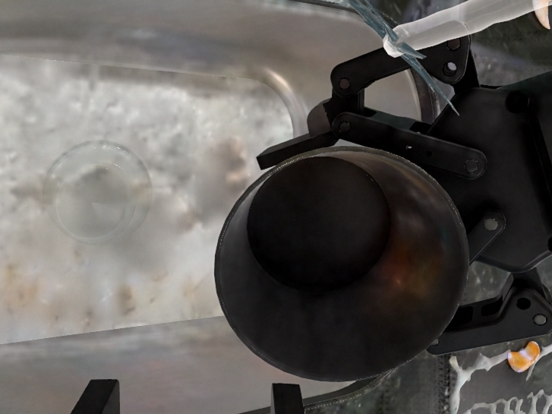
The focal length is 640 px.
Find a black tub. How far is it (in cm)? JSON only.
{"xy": [384, 233], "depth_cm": 32.5}
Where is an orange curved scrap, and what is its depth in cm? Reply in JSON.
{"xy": [523, 361], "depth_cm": 61.3}
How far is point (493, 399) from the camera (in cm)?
61.0
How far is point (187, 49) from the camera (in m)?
0.559
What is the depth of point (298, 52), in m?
0.571
